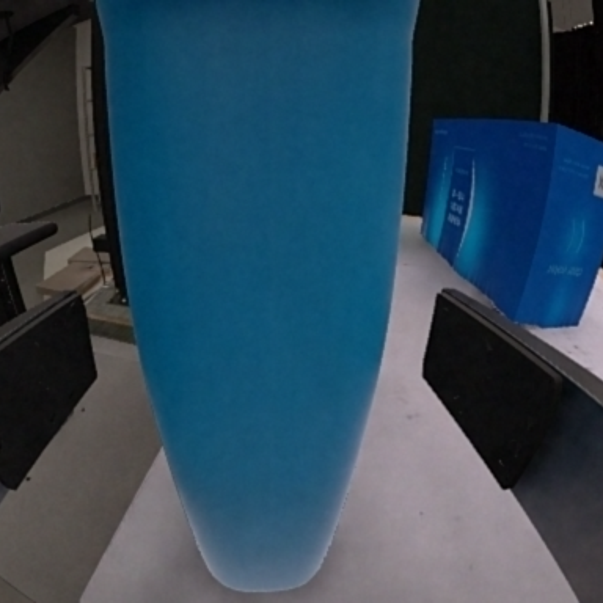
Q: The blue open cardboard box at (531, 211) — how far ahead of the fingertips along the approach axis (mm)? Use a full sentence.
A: The forward offset of the blue open cardboard box at (531, 211) from the gripper's fingertips along the gripper's pointing direction is 139 mm.
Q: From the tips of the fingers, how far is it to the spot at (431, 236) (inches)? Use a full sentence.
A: The separation between the fingertips and the spot at (431, 236) measures 16 in.
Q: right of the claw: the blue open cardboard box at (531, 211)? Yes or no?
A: yes
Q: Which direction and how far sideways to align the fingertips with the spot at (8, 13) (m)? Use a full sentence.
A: The lateral shift required before the jaws line up with the spot at (8, 13) is 0.27 m to the left.
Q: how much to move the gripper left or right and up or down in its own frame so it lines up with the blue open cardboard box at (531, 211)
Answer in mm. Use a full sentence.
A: To center the blue open cardboard box at (531, 211) on the tool axis, the gripper moves 207 mm to the right and 35 mm up.
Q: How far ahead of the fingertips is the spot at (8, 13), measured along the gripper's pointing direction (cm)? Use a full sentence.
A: The approach depth from the fingertips to the spot at (8, 13) is about 21 cm.
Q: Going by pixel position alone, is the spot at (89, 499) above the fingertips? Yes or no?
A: No.
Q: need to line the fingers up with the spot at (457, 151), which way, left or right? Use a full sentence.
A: Measured against the claw, the spot at (457, 151) lies right.
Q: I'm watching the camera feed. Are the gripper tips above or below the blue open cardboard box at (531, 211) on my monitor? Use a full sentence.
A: In the image, the gripper tips are below the blue open cardboard box at (531, 211).
